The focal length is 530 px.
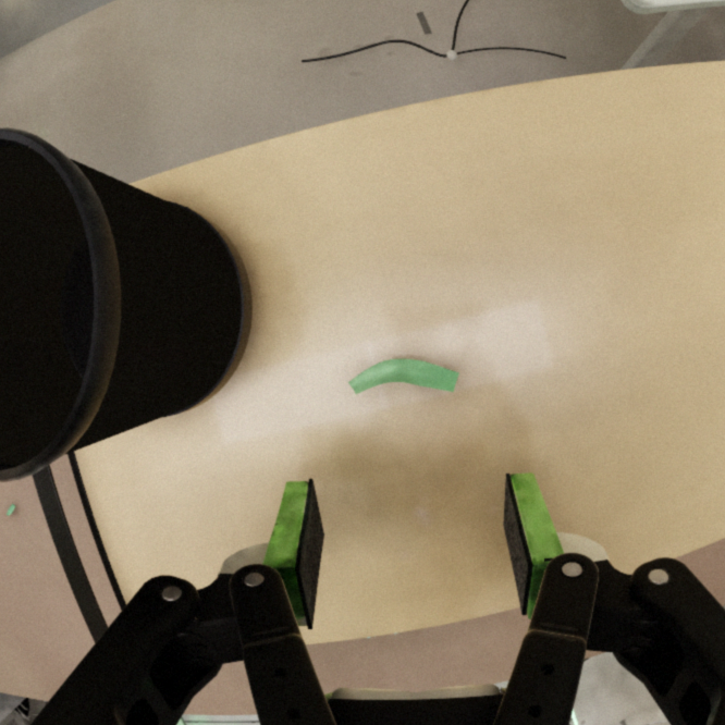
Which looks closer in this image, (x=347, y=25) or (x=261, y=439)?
(x=261, y=439)

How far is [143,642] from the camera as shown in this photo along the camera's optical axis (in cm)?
9.3

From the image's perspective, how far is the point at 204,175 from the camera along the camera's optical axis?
18.7cm

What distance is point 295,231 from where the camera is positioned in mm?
186

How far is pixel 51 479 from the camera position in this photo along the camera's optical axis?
184 mm

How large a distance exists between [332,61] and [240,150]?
1.376 metres

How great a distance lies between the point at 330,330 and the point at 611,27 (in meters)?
1.611

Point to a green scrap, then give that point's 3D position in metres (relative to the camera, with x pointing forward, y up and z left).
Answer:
[390, 373], at (0.184, -0.004, -0.010)

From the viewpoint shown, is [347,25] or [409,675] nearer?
[409,675]

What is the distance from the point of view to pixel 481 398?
18.5 centimetres

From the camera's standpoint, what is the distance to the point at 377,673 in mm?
567

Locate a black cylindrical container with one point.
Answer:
[74,307]

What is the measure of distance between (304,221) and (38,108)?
1.829 m

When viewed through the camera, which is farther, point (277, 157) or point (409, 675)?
point (409, 675)

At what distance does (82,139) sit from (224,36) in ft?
1.821

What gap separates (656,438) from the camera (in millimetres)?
180

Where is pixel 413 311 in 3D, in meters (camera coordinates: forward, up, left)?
(0.184, 0.018, -0.018)

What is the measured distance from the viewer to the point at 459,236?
18.0 cm

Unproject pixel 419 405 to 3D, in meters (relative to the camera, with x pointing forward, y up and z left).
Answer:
(0.187, -0.015, -0.020)
